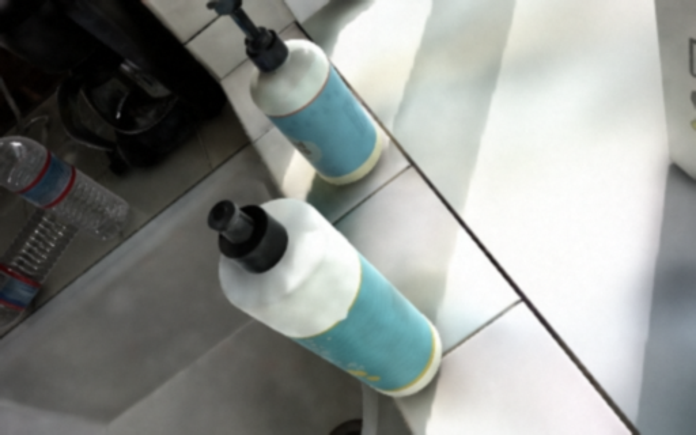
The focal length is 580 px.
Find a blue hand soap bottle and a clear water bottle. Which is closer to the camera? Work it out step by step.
Blue hand soap bottle: at (314, 128), depth ≈ 44.9 cm
Clear water bottle: at (87, 208), depth ≈ 72.8 cm
Depths: 44.9 < 72.8
Closer: blue hand soap bottle
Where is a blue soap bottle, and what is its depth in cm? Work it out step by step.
Location: (336, 313)
Edges: (303, 346), (369, 262)
Size in pixels = sqrt((369 - 303)^2 + (346 - 262)^2) = 107 px
Real size ≈ 5.7 cm
Distance from the camera = focal length * real size / size in pixels = 580 * 5.7 / 107 = 30.9 cm
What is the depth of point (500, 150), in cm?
45.6
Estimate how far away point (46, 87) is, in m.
1.072
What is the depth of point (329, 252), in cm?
27.2
